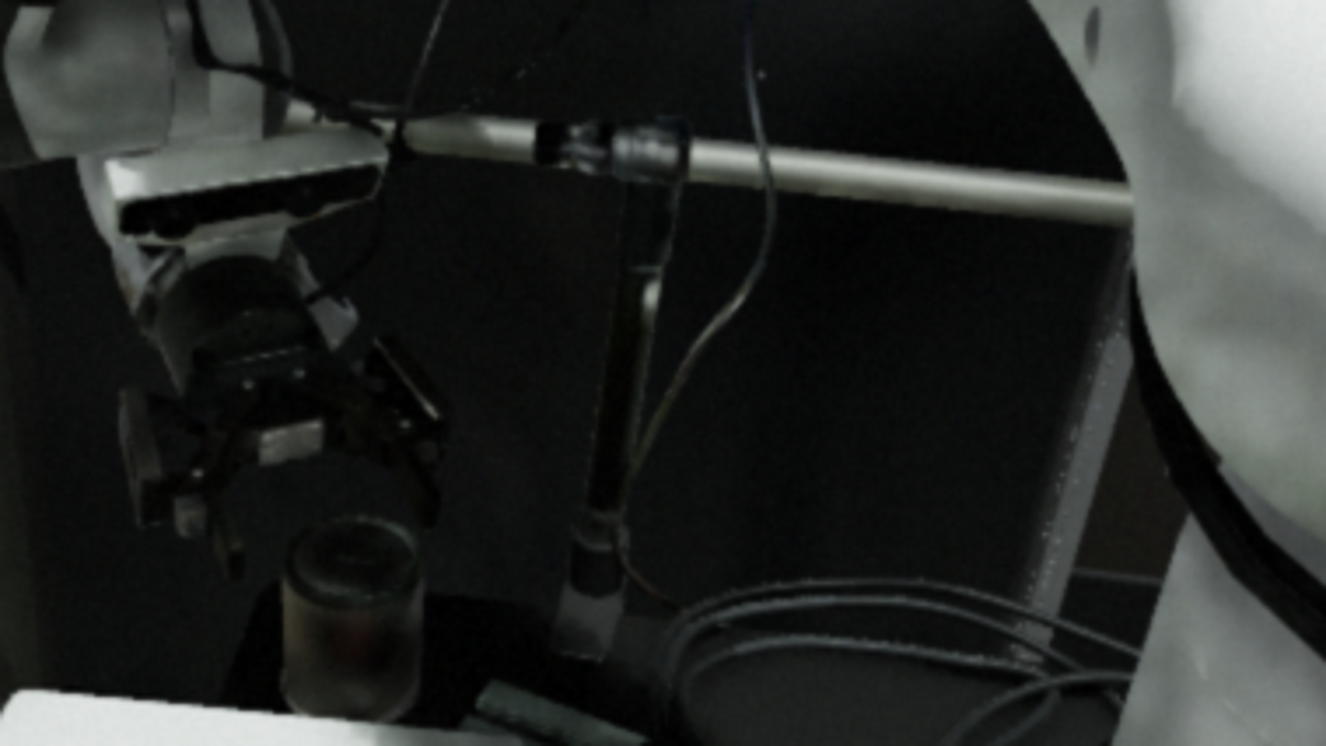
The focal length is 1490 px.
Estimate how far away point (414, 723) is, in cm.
64.4
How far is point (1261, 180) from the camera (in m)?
0.201
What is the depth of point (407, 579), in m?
0.619
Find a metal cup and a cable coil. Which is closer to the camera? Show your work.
Metal cup: at (344, 604), depth ≈ 60.6 cm
Cable coil: at (683, 639), depth ≈ 68.3 cm
Comparison: 60.6 < 68.3
Closer to the camera: metal cup
